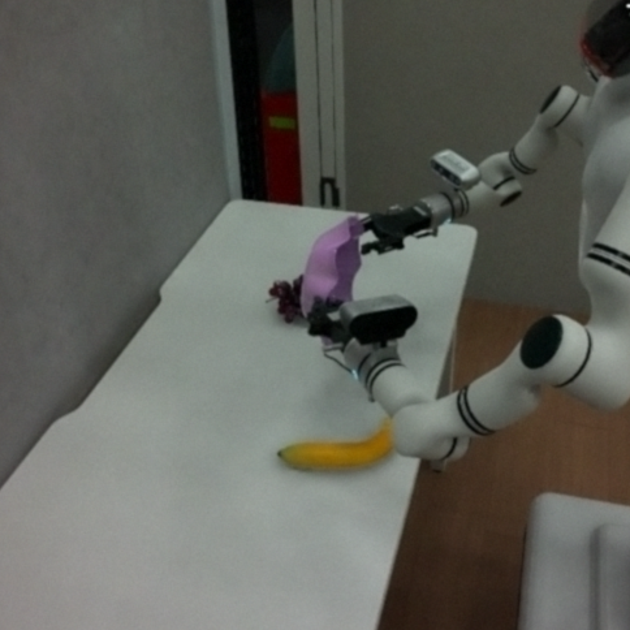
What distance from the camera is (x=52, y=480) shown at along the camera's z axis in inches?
50.10

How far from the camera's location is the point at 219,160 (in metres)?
1.90

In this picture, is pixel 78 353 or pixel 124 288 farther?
pixel 124 288

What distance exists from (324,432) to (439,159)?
0.50 m

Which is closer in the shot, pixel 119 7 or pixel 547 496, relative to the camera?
pixel 119 7

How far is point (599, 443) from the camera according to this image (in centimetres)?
230.3

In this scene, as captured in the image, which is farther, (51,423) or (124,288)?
(124,288)

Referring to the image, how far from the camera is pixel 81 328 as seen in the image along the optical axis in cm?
143.4

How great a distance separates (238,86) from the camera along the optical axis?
216.3cm

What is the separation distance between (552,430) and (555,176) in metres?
0.79

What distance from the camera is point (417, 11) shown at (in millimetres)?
2355

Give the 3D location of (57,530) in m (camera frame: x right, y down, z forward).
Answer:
(-0.368, 0.308, 1.196)

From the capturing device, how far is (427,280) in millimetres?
1674

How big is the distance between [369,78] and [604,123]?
5.293 feet

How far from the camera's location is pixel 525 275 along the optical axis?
9.079ft

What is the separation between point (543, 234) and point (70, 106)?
1.77 meters

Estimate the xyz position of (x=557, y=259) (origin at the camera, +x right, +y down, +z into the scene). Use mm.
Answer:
(806, -184, 2697)

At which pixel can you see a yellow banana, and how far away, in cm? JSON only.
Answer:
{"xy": [350, 457], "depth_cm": 124.4}
